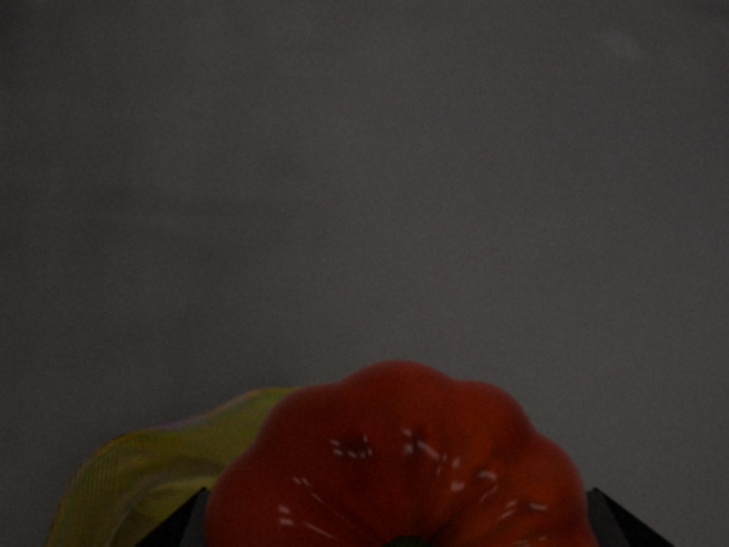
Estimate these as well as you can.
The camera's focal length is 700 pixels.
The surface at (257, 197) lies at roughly 359 millimetres from the camera.
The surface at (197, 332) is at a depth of 336 millimetres.
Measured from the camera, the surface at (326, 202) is 358 millimetres away.
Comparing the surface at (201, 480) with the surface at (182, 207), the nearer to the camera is the surface at (201, 480).
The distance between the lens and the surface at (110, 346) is 334 millimetres.
